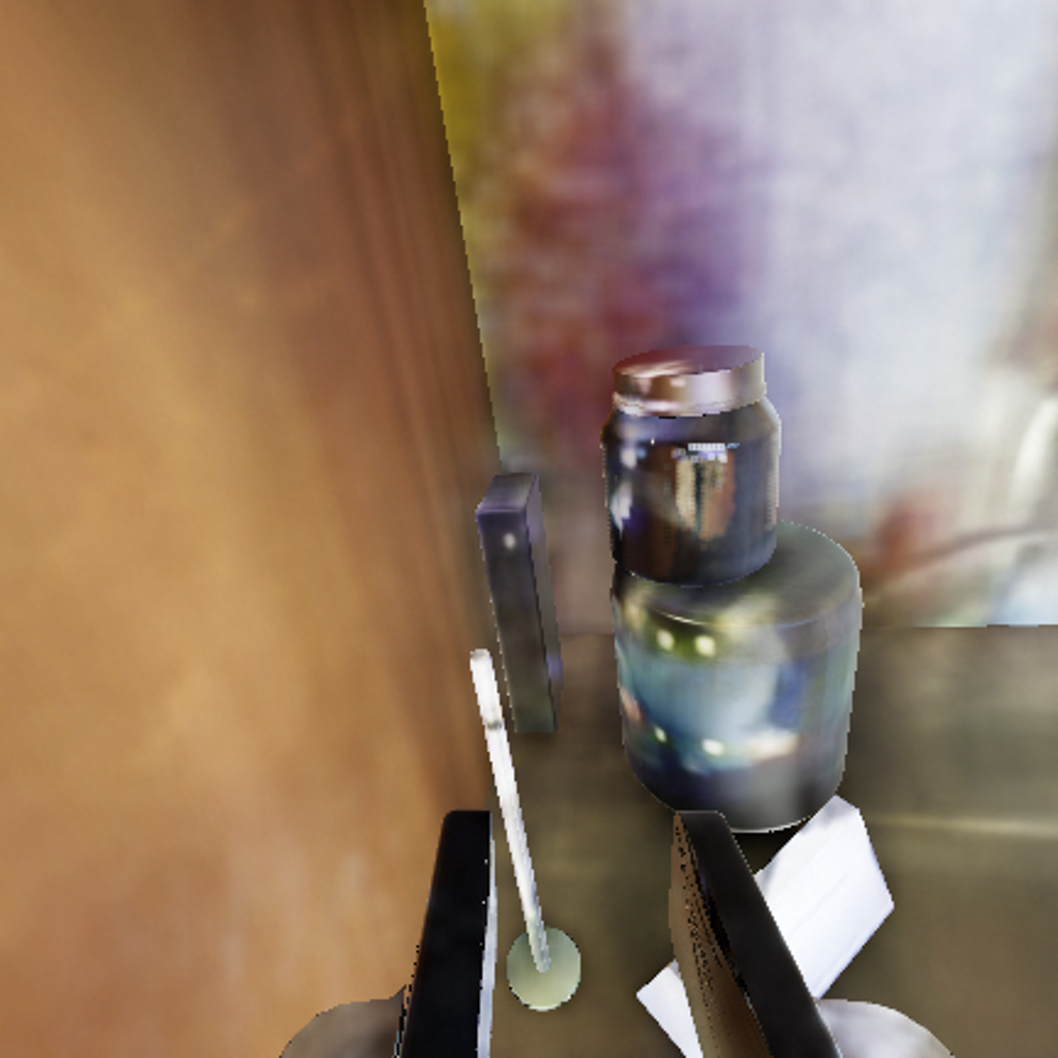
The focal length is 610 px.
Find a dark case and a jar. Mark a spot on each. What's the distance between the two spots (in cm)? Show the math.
Dark case: pixel (535, 664), depth ≈ 29.0 cm
Jar: pixel (674, 503), depth ≈ 21.1 cm
Difference across the image ≈ 8.7 cm
Depth difference = 29.0 − 21.1 = 7.9 cm
Total distance = √(difference across the image² + depth difference²) = √(8.7² + 7.9²) = 11.8 cm
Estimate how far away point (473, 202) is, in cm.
28.3
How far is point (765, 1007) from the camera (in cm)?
5.8
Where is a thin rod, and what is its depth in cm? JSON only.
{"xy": [552, 980], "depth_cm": 20.4}
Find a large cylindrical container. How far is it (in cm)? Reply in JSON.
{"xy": [748, 657], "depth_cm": 20.5}
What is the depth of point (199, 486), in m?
0.111
